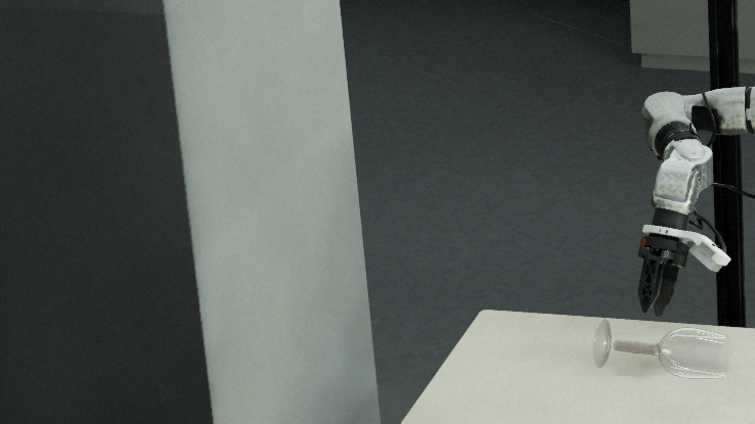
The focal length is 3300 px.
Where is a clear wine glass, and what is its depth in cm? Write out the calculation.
Pixel: (676, 354)
Endpoints: (593, 342), (731, 357)
Apparent size = √((731 - 593)² + (357 - 342)²) = 139 px
Real size ≈ 18.7 cm
Depth = focal length × real size / apparent size = 3300 × 18.7 / 139 = 444.0 cm
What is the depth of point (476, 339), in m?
4.615
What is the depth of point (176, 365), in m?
3.933
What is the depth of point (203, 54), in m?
3.864
